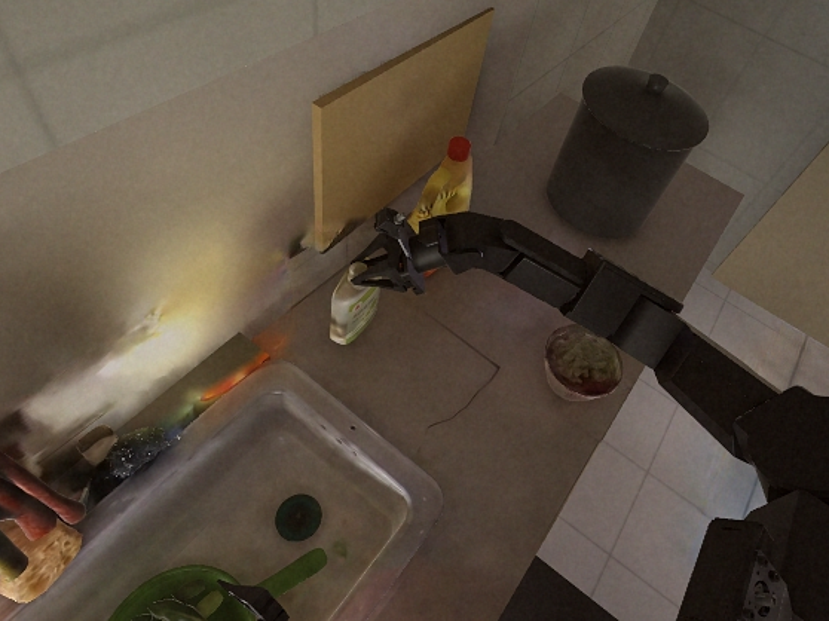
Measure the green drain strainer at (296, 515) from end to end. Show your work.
Real size ≈ 7.0 cm
Opposite edges: (283, 502), (314, 533)
Size in pixels = sqrt((314 - 283)^2 + (533 - 502)^2) = 44 px
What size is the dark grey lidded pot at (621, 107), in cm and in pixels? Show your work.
Real size ≈ 35.3 cm
Opposite edges: (565, 221), (666, 78)
Size in pixels = sqrt((666 - 565)^2 + (221 - 78)^2) = 175 px
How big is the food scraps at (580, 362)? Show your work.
Real size ≈ 12.6 cm
Opposite edges: (555, 337), (608, 390)
Size in pixels = sqrt((608 - 555)^2 + (390 - 337)^2) = 75 px
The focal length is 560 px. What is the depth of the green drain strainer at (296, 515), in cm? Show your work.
Distance = focal length * real size / size in pixels = 560 * 7.0 / 44 = 89.1 cm
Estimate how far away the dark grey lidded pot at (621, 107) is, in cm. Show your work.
Distance = focal length * real size / size in pixels = 560 * 35.3 / 175 = 113.0 cm
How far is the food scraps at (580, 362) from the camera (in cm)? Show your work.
Distance = focal length * real size / size in pixels = 560 * 12.6 / 75 = 94.1 cm
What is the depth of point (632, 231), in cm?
125.5
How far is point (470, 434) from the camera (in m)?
0.914
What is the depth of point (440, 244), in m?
0.777
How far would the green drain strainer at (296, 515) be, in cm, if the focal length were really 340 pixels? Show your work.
Distance = focal length * real size / size in pixels = 340 * 7.0 / 44 = 54.1 cm
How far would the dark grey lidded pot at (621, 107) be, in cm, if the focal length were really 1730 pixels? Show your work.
Distance = focal length * real size / size in pixels = 1730 * 35.3 / 175 = 349.0 cm
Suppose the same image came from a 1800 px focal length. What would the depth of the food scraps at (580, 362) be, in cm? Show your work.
Distance = focal length * real size / size in pixels = 1800 * 12.6 / 75 = 302.4 cm
